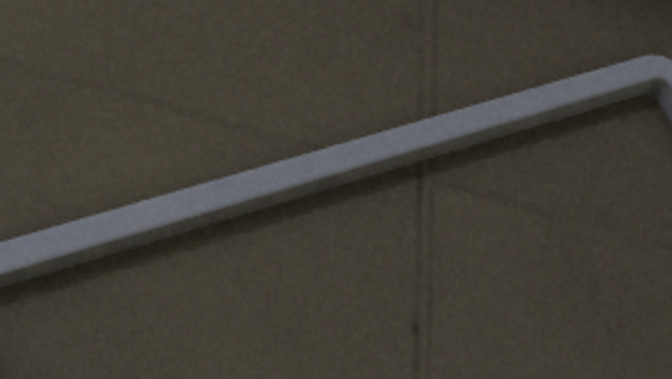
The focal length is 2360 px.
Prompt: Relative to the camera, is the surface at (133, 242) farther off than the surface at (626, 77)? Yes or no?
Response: No

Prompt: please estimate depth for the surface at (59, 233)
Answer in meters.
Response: About 1.20 metres

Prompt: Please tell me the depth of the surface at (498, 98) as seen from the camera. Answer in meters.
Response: About 1.37 metres

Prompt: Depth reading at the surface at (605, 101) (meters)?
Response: About 1.42 metres

